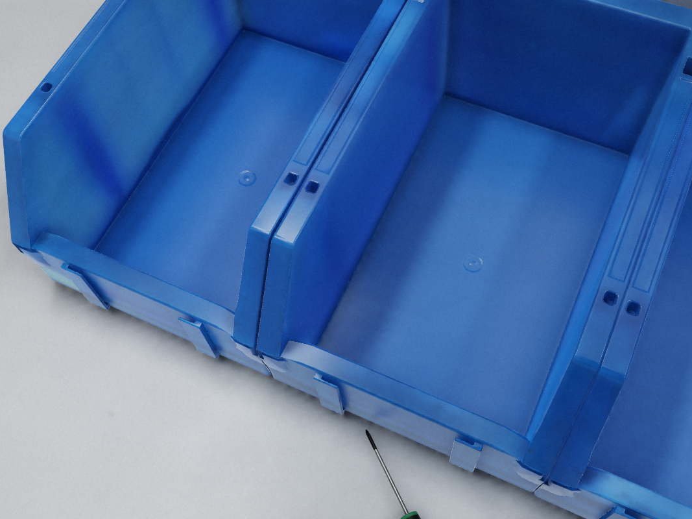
Tell me how far into the scene pixel (71, 320) sits, measured from the camera.
=> Roughly 0.476 m from the viewpoint.
How far away does pixel (656, 42) sit from the point where this was shot?
=> Looks like 0.420 m.
depth from camera for pixel (35, 447)
=> Maybe 0.442 m.
Figure out whether pixel (661, 112) or pixel (430, 97) is nearer the camera.
=> Pixel (661, 112) is in front.
From the camera, how far is pixel (310, 438)?
=> It's 0.435 m away.
